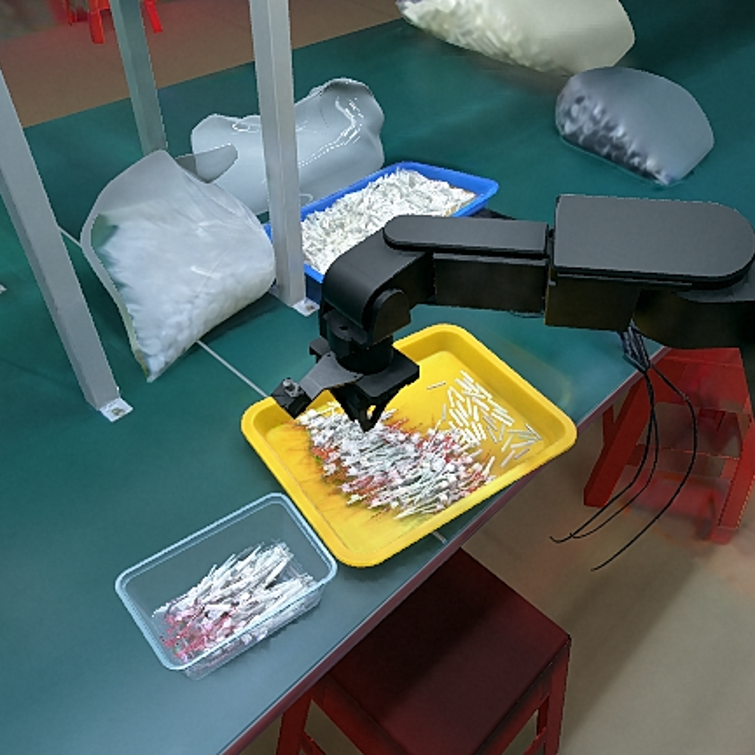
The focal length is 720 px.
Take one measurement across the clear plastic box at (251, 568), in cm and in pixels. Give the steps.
Physical size ≈ 17.2 cm
Edges: (145, 636), (312, 529)
Size in the image = √((312 - 145)² + (636 - 529)²) = 198 px
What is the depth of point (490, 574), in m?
1.064
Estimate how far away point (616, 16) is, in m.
1.909
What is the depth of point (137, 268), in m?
0.916
